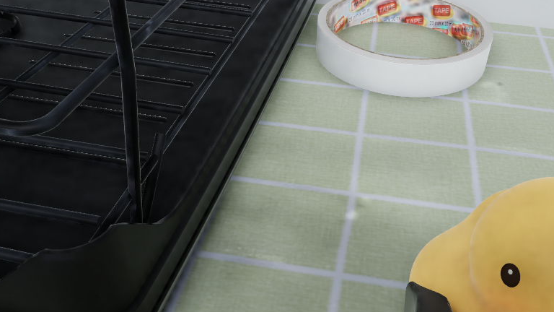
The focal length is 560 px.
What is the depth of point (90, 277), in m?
0.134
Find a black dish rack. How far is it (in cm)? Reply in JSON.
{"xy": [47, 243], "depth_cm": 17.0}
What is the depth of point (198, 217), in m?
0.182
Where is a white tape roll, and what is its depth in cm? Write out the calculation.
Location: (457, 75)
Endpoints: (316, 33), (488, 52)
Size in the image = √((488 − 316)² + (52 − 33)²) = 173 px
Real size ≈ 8.4 cm
Distance from the camera = focal length × real size / size in the image = 560 × 8.4 / 173 = 27.2 cm
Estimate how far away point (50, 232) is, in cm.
17.3
